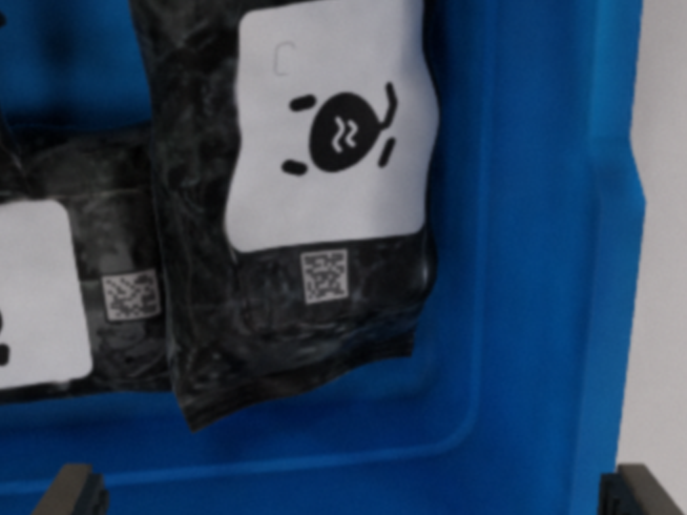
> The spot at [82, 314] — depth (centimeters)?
about 24.9 centimeters
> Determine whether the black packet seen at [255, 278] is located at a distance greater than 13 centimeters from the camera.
yes
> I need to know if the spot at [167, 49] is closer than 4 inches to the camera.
no
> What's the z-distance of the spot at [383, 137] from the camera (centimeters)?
about 23.8 centimeters
